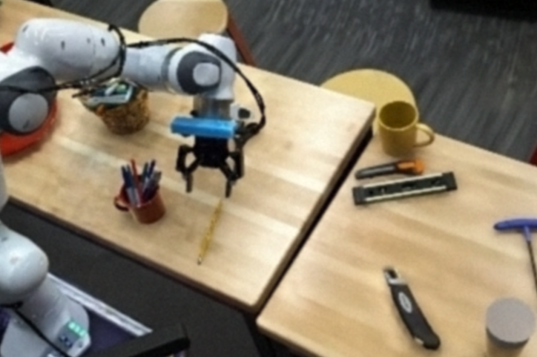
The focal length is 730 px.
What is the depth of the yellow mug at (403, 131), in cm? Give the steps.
Physical size ≈ 12.3 cm
Edge pixels: (389, 101), (412, 151)
Size in pixels = √((412 − 389)² + (151 − 101)²) = 55 px
Distance = focal length × physical size / size in pixels = 730 × 12.3 / 55 = 163.3 cm
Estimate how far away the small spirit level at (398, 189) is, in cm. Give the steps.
Physical size ≈ 22.0 cm
Edge pixels: (352, 197), (455, 180)
Size in pixels = √((455 − 352)² + (197 − 180)²) = 104 px
Distance = focal length × physical size / size in pixels = 730 × 22.0 / 104 = 154.4 cm
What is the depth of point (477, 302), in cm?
140.6
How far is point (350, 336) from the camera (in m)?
1.416
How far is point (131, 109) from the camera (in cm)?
175.1
